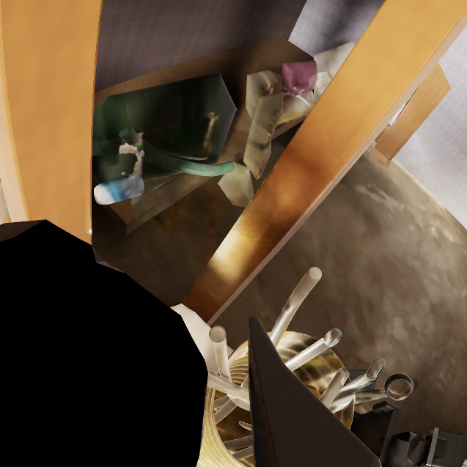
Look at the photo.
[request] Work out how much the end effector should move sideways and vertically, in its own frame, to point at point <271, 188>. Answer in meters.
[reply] right: 0.043 metres, then down: 0.060 metres
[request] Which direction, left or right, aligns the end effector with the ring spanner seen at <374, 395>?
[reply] right
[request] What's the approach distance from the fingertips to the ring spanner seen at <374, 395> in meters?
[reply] 0.031 metres
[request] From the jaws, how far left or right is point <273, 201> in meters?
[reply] right: 0.045 metres
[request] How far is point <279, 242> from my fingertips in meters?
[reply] 0.274 metres
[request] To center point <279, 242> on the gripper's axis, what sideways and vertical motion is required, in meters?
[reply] right: 0.054 metres, then down: 0.121 metres
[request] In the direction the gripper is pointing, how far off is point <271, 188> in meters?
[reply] 0.243 metres
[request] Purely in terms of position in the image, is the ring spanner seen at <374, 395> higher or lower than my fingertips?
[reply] lower
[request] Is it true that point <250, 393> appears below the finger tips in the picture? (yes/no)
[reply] yes
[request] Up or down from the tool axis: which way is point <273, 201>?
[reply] down
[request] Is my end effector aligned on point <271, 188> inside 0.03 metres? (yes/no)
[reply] no
